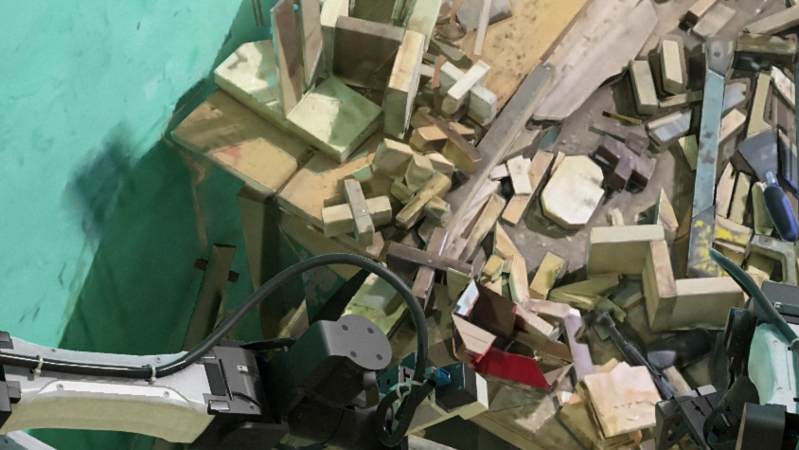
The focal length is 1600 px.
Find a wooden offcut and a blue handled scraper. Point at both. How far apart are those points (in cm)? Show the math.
Wooden offcut: at (671, 57), depth ≈ 206.7 cm
Blue handled scraper: at (766, 143), depth ≈ 201.2 cm
Difference in the image plane ≈ 16.0 cm
Depth difference = 206.7 - 201.2 = 5.5 cm
Total distance = √(difference in the image plane² + depth difference²) = √(16.0² + 5.5²) = 16.9 cm
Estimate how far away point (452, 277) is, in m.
1.78
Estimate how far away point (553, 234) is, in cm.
192.8
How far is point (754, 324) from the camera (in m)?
1.36
